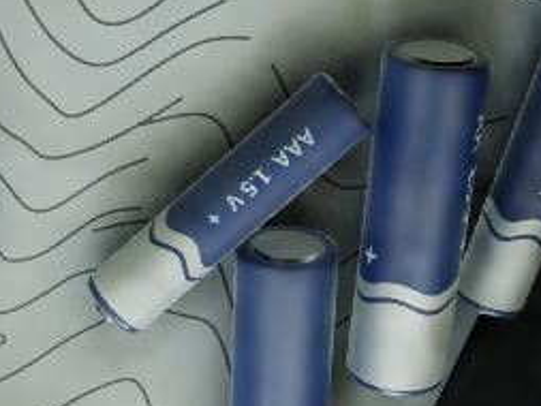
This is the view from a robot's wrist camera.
What's the distance from my viewpoint to the small battery near column 512, row 270? 0.217 m
What depth would a depth sensor at the camera report for the spot at pixel column 520, row 375? 0.224 m
What is the distance between the camera and the spot at pixel column 122, row 165? 0.209 m
What's the depth of the spot at pixel column 9, row 28 in this frame? 0.198 m
Give me the range from the camera to the spot at pixel column 287, row 101. 0.206 m
